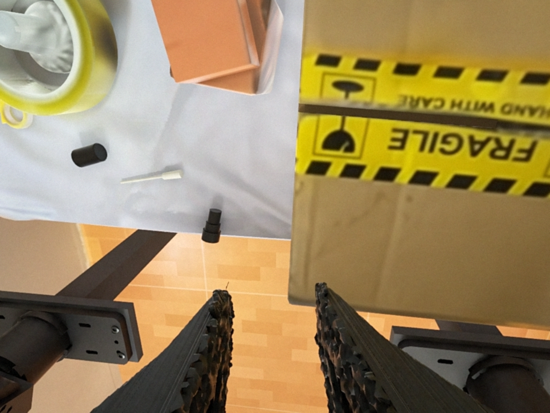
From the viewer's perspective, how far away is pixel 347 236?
0.17 meters

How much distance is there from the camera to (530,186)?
0.494ft

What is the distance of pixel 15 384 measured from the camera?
0.29 meters

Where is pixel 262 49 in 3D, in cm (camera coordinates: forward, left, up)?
(19.0, 0.7, 9.5)

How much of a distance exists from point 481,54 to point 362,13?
5.4 centimetres

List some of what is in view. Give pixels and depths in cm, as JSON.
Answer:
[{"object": "black stepped cylinder", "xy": [214, 221], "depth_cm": 30.2}, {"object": "yellow tape roll", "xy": [84, 25], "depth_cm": 23.5}, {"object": "cream-white rod", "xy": [168, 174], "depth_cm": 29.8}]

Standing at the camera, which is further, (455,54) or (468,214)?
(468,214)

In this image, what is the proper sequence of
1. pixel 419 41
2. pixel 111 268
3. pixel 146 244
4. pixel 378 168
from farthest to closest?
pixel 146 244 → pixel 111 268 → pixel 378 168 → pixel 419 41

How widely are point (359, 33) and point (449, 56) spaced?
40 mm

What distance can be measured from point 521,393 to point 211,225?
0.31 metres

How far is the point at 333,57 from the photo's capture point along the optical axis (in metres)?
0.14

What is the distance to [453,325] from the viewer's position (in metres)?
0.38

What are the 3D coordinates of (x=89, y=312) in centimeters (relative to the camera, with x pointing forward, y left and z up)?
(35.8, 21.1, -12.0)

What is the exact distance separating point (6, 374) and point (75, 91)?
27.9cm

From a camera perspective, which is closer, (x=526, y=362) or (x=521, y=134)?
(x=521, y=134)

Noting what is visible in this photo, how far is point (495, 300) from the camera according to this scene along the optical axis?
0.17 metres

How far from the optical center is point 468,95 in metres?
0.14

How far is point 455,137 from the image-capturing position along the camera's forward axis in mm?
147
